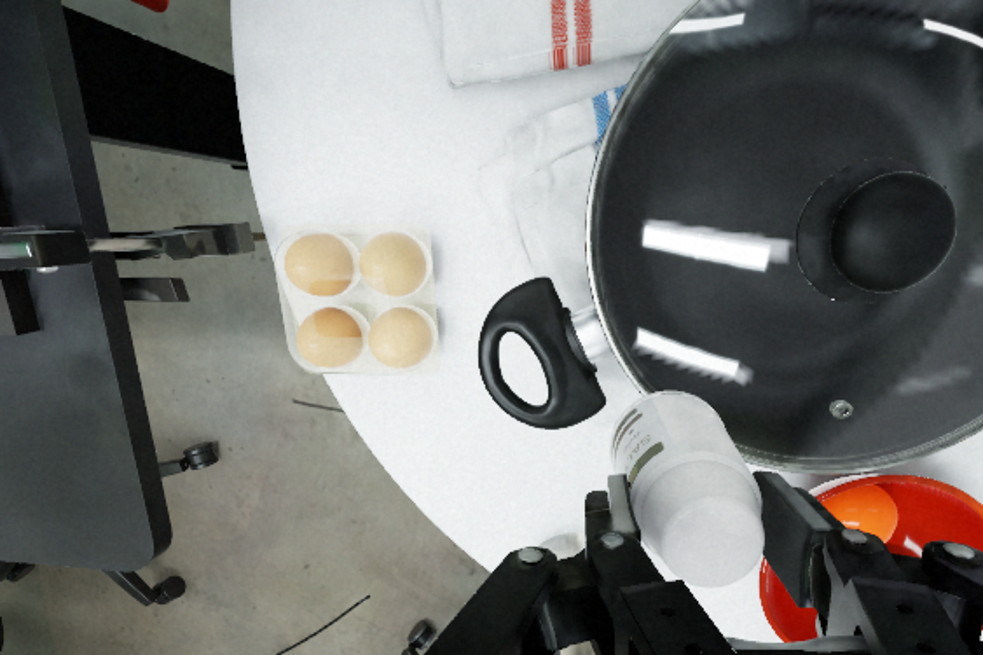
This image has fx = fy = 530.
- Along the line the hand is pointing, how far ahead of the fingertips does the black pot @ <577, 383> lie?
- 0.123 meters
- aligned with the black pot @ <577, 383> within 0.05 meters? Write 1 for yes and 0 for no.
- 1
